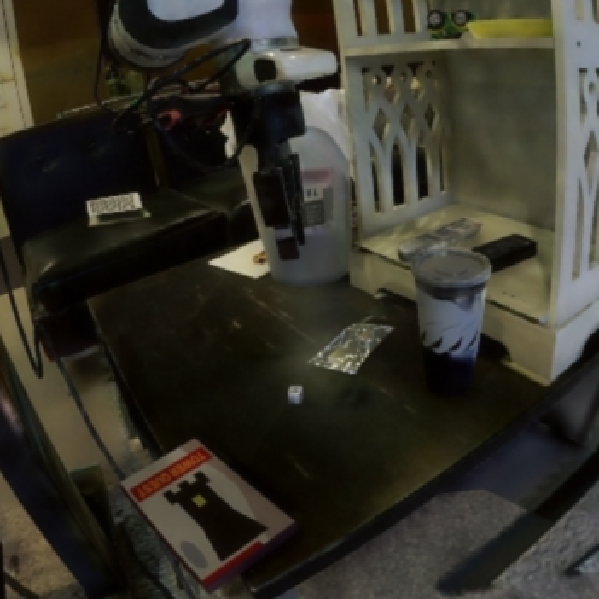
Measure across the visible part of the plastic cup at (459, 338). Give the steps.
Physical size ≈ 17.2 cm
Endpoints: (448, 247), (466, 390)
Size in the image = √((466 − 448)² + (390 − 247)²) = 144 px
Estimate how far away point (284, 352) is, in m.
0.73
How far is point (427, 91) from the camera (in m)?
0.83
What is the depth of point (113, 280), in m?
1.35
